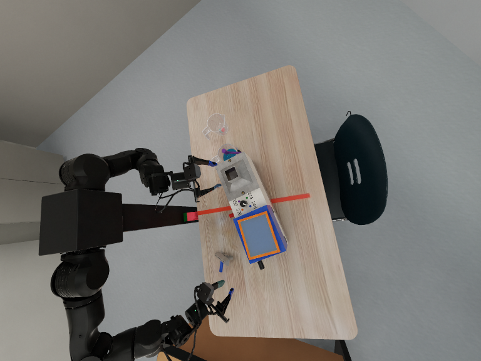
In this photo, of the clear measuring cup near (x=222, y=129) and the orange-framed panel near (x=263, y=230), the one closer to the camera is the orange-framed panel.
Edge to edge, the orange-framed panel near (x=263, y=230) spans 11.1 cm.
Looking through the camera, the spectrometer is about 68.6 cm away.
